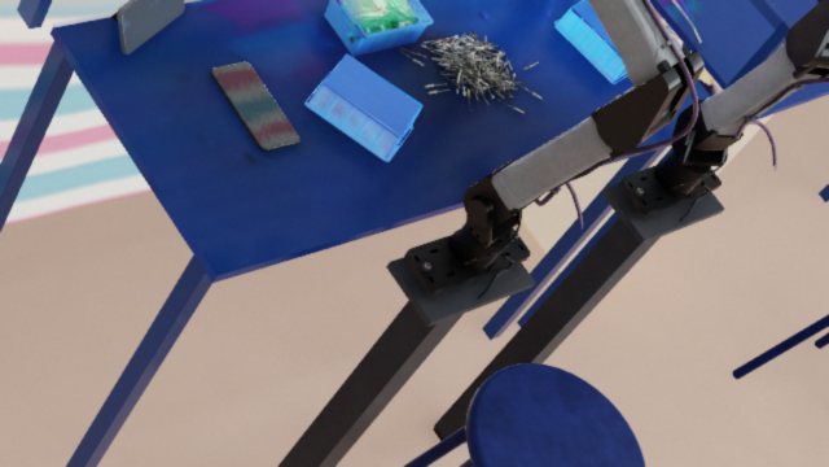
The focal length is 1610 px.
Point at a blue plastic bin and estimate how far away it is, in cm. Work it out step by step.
Location: (384, 108)
Opposite edges: (345, 134), (384, 79)
Size in pixels = sqrt((384 - 345)**2 + (134 - 79)**2) = 67 px
Actual size ~ 10.2 cm
Depth = focal length * actual size / size in pixels = 1610 * 10.2 / 67 = 245.1 cm
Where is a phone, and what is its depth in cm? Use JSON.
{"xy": [250, 86], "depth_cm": 225.9}
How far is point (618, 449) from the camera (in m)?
2.57
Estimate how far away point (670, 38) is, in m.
1.89
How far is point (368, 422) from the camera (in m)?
2.48
